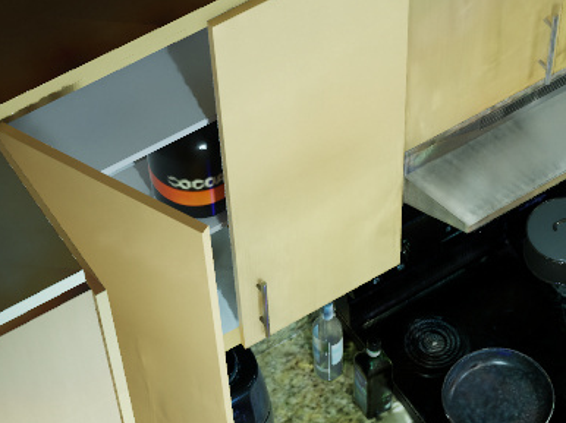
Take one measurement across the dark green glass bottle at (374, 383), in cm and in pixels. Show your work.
Real size ≈ 9.8 cm
Endpoints: (353, 383), (392, 383)
Apparent size = 392 − 353 = 39 px
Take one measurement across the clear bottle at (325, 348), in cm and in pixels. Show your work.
Real size ≈ 7.4 cm
Endpoints: (312, 348), (342, 348)
Apparent size = 342 − 312 = 30 px
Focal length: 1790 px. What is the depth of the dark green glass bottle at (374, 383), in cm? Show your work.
Depth = focal length × real size / apparent size = 1790 × 9.8 / 39 = 449.8 cm
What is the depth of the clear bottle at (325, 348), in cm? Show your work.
Depth = focal length × real size / apparent size = 1790 × 7.4 / 30 = 441.5 cm
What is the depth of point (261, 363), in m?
4.56
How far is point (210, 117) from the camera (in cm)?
335.1
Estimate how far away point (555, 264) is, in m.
4.54
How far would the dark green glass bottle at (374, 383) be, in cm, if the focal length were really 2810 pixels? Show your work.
Depth = focal length × real size / apparent size = 2810 × 9.8 / 39 = 706.1 cm
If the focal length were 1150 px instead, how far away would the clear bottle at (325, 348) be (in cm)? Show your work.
Depth = focal length × real size / apparent size = 1150 × 7.4 / 30 = 283.7 cm
